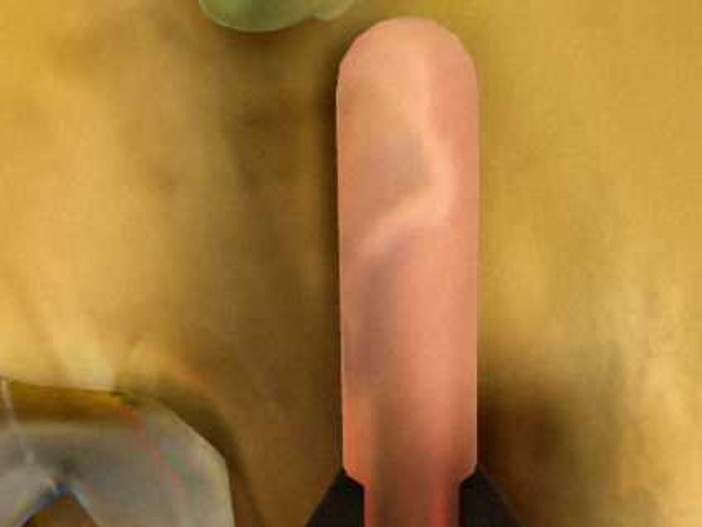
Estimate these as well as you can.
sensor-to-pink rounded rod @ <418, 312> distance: 8.8 centimetres.
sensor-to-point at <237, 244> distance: 12.1 centimetres.
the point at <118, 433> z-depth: 13.0 centimetres.
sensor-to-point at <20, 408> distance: 13.3 centimetres.
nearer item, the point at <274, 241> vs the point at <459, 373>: The point at <459, 373>.
